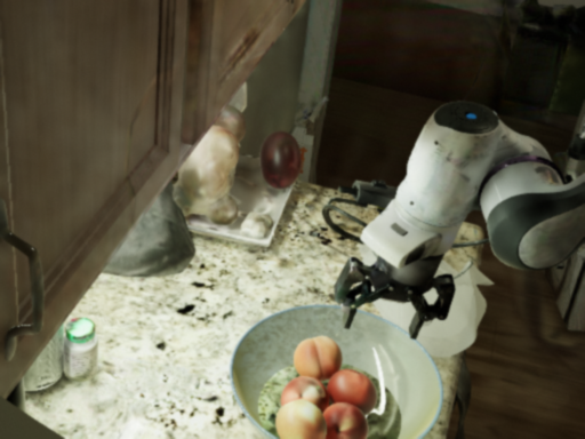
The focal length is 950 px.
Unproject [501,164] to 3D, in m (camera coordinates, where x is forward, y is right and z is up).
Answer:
(1.082, 0.238, 0.063)

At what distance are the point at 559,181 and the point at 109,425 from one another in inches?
26.62

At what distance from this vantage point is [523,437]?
103.23 inches

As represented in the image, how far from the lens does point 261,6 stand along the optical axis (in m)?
1.086

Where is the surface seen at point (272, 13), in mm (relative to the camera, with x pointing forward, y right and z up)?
(1128, -24, 245)

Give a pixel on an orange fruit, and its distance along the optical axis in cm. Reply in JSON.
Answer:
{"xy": [307, 356], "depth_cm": 132.7}

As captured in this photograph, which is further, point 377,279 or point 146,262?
point 146,262

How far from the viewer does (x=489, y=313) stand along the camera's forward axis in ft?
10.017

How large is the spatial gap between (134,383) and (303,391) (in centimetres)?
25.3

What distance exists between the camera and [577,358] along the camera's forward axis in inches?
115.05

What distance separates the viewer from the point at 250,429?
131.5cm

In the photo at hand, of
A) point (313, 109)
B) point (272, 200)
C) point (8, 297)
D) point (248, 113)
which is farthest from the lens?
point (313, 109)

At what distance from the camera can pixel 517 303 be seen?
311.4 centimetres

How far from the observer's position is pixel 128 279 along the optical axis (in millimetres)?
1552

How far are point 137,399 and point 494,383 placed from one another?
1.677m

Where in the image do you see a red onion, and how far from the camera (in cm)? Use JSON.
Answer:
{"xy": [285, 167], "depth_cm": 174.3}

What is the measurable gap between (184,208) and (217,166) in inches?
3.84

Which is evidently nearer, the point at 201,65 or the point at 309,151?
the point at 201,65

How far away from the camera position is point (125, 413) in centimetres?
131.3
